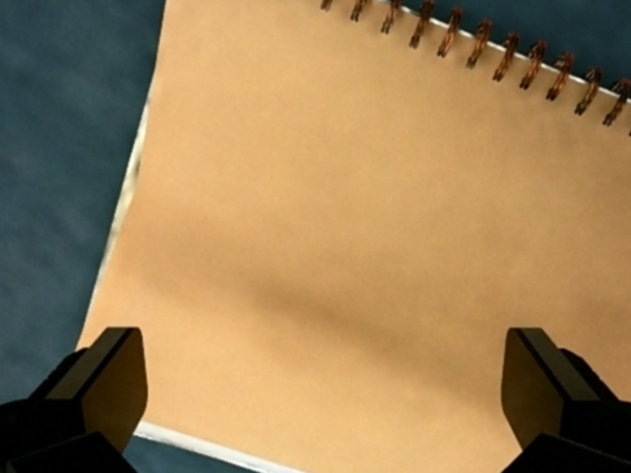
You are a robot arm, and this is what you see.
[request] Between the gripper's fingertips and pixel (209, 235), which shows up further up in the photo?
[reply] Pixel (209, 235)
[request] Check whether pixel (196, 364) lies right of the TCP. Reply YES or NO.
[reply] NO
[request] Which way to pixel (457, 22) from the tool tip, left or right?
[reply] Right
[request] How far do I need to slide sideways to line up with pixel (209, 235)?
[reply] Left 0.03 m
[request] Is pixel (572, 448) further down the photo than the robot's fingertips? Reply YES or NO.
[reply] YES
